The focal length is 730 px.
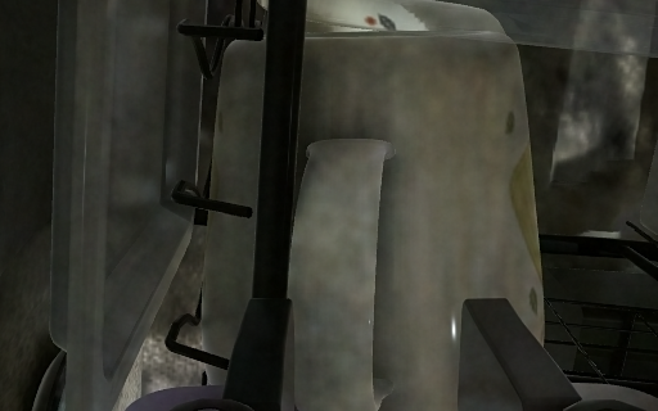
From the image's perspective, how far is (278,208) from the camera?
0.500ft

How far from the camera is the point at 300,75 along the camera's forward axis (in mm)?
147

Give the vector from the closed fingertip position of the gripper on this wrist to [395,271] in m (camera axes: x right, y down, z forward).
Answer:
(0.007, -0.009, 0.053)

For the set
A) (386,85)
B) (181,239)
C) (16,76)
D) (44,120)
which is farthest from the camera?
(181,239)

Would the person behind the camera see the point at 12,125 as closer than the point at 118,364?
No

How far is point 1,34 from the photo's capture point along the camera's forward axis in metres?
0.196

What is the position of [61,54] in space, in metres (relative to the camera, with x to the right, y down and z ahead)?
(-0.054, -0.031, 0.147)

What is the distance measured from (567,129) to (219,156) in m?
0.289

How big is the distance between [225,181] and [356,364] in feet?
0.237

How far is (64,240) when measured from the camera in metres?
0.154

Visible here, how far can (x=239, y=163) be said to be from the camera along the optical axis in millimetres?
189

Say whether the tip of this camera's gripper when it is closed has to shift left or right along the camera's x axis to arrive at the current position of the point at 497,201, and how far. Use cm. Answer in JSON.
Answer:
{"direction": "right", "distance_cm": 3.4}

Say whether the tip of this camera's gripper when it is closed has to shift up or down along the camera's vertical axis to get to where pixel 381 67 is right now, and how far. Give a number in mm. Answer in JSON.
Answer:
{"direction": "up", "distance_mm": 58}

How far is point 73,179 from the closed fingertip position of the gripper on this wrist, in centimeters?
6.4

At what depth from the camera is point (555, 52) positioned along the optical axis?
42.1 cm

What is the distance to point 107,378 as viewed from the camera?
16.3cm

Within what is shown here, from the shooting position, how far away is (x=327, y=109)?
0.173 m

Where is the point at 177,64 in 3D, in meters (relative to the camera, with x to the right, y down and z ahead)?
(-0.064, -0.059, 0.307)

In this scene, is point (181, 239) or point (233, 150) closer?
point (233, 150)

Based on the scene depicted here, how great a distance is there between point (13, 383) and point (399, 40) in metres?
0.172

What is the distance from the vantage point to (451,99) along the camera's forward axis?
17.5 cm

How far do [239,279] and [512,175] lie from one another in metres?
0.076

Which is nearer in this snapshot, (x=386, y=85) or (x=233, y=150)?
(x=386, y=85)

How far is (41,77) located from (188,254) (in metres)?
0.215

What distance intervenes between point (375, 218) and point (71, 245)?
0.193ft

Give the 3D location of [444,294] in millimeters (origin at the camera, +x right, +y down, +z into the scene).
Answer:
(28, 22, 179)

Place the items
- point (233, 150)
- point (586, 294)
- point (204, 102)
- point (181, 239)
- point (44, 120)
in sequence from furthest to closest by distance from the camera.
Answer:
point (204, 102), point (586, 294), point (181, 239), point (44, 120), point (233, 150)
